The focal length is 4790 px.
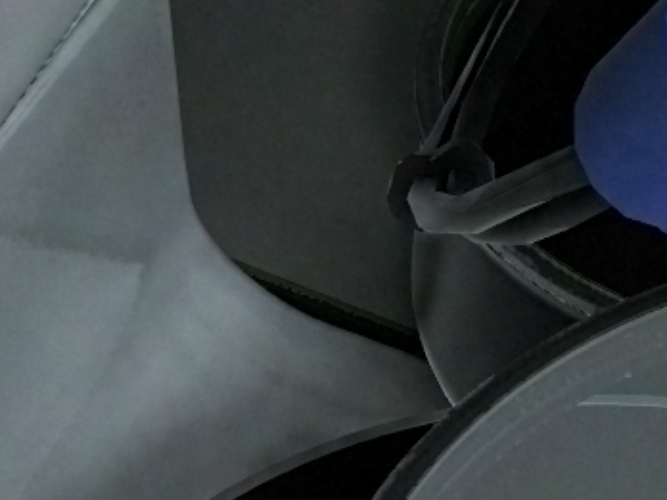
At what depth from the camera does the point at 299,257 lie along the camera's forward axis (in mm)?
1049

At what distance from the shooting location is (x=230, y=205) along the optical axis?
3.475 ft

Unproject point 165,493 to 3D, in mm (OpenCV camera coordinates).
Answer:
(-35, 51, 996)

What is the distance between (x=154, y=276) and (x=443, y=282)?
0.221ft

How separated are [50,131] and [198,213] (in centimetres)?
11.3

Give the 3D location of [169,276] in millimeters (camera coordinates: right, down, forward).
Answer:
(-35, 6, 1017)

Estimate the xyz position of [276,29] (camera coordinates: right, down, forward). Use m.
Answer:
(-0.013, -0.051, 1.101)

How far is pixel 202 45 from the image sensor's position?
1096 mm

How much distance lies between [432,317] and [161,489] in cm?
6.7

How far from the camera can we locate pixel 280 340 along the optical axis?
40.53 inches

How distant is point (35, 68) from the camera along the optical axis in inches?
34.58

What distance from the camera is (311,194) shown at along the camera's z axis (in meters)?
1.063

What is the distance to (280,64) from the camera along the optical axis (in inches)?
43.02

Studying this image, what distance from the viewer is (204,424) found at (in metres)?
1.010

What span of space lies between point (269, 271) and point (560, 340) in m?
0.283

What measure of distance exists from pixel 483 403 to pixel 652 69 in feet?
1.005

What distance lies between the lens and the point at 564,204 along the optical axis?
50.2 cm
